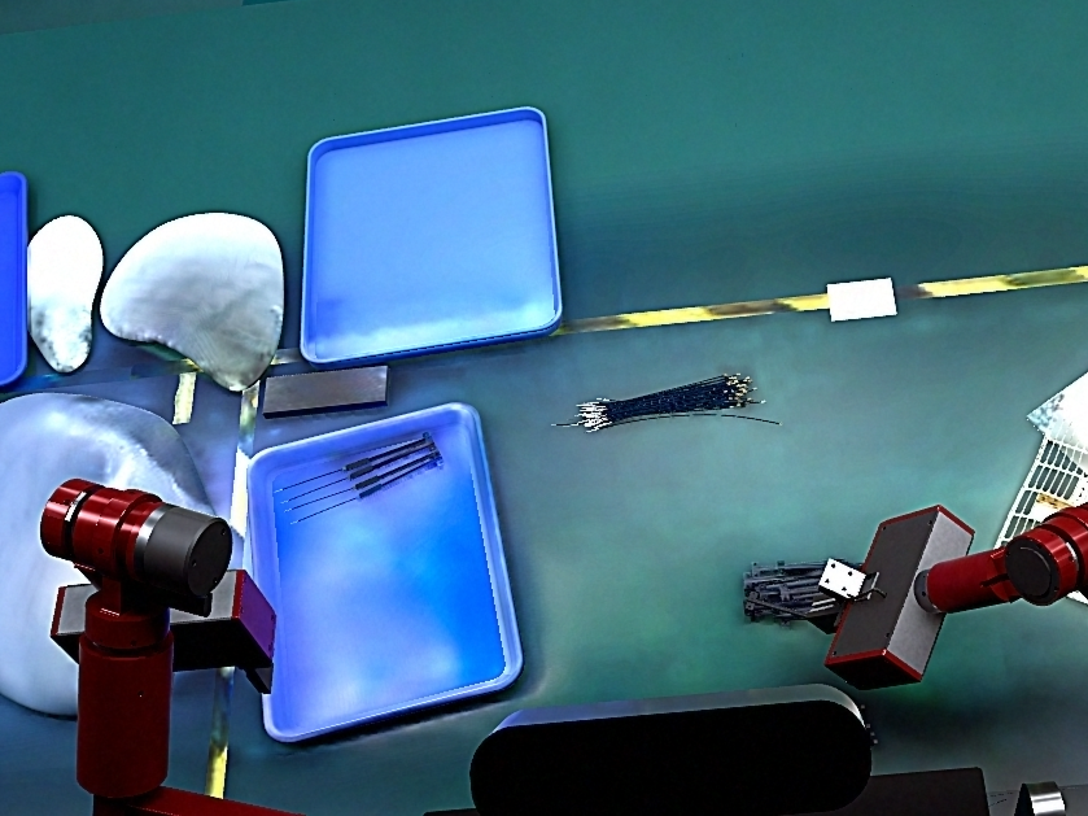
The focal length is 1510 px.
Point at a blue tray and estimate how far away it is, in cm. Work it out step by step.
Location: (416, 213)
Edge pixels: (303, 257), (554, 219)
Size in pixels = √((554 - 303)² + (257 - 219)²) = 254 px
Real size ≈ 29.5 cm
Distance from the camera = focal length × real size / size in pixels = 1510 × 29.5 / 254 = 175.4 cm
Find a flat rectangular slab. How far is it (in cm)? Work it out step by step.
Location: (323, 398)
Edge pixels: (263, 398), (388, 386)
Size in pixels = √((388 - 263)² + (398 - 386)²) = 126 px
Real size ≈ 13.9 cm
Distance from the camera = focal length × real size / size in pixels = 1510 × 13.9 / 126 = 166.6 cm
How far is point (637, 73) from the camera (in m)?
1.88
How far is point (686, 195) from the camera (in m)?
1.76
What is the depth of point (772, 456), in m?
1.54
